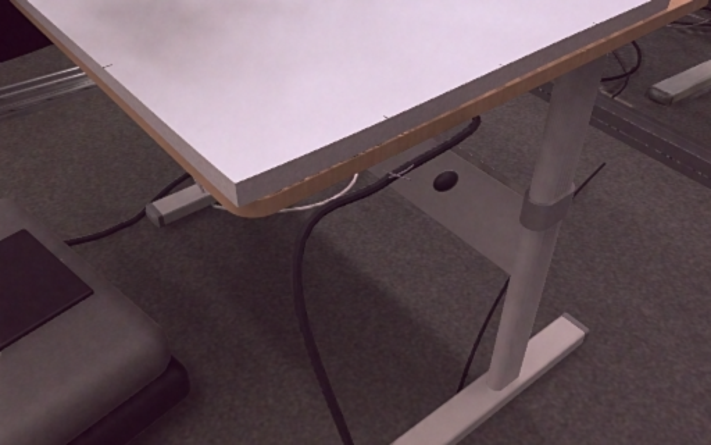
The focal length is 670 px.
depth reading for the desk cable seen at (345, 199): 0.5 metres
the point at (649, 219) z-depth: 1.4 metres
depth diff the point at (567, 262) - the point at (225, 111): 0.8 metres
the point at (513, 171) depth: 1.5 metres
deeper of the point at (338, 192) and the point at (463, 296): the point at (338, 192)
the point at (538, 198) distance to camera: 0.8 metres
